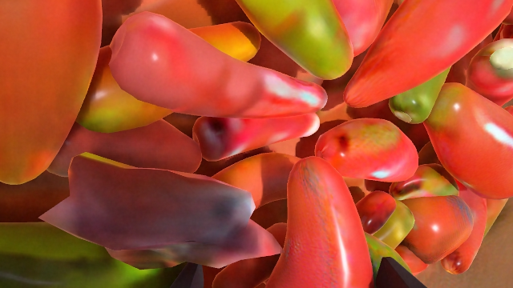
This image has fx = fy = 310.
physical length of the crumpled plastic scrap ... 6 cm
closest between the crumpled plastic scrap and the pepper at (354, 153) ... the crumpled plastic scrap
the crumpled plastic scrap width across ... 3 cm
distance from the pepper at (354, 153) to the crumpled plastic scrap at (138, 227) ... 11 cm
